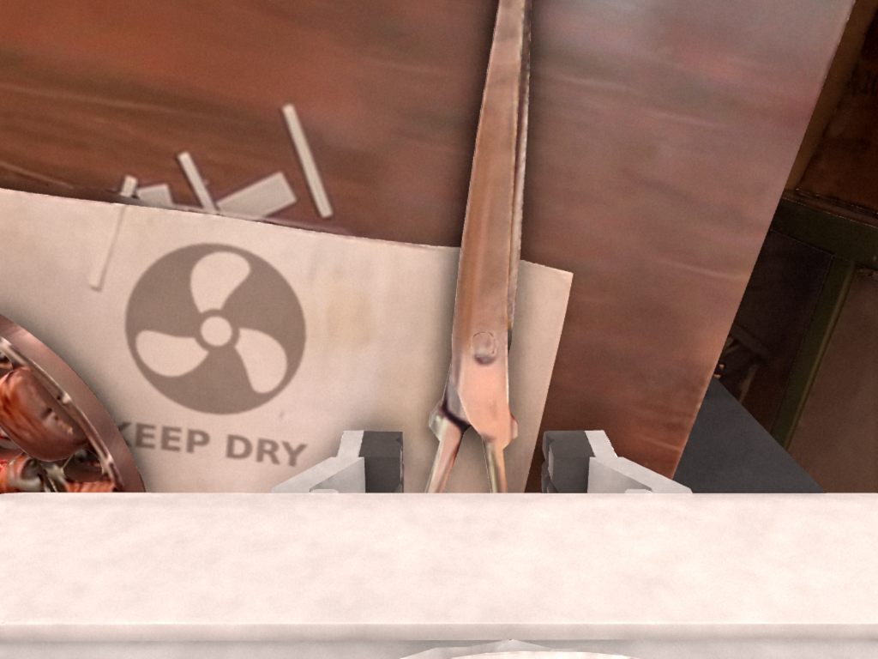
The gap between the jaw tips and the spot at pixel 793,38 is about 0.121 metres.
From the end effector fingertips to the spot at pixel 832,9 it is 0.130 metres.
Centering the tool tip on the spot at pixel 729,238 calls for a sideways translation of 0.060 metres right.
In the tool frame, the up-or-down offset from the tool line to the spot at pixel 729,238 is 0.054 metres up.
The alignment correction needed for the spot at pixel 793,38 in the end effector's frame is 0.070 metres right and 0.099 metres up.
